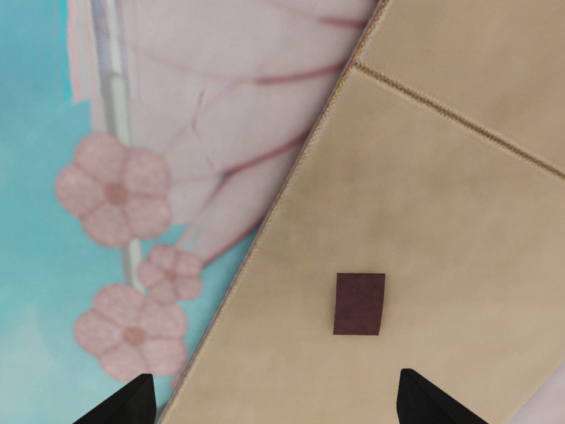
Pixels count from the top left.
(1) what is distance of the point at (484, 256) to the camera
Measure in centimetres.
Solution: Looks like 18.3 centimetres.
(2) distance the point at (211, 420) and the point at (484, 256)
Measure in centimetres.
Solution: It comes to 17.5 centimetres.
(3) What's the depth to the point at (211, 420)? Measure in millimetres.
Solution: About 218 millimetres.
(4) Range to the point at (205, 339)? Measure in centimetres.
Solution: About 20.0 centimetres.
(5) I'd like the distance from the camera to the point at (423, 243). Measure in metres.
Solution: Estimated at 0.181 metres.
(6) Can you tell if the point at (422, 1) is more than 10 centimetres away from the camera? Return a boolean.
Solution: true
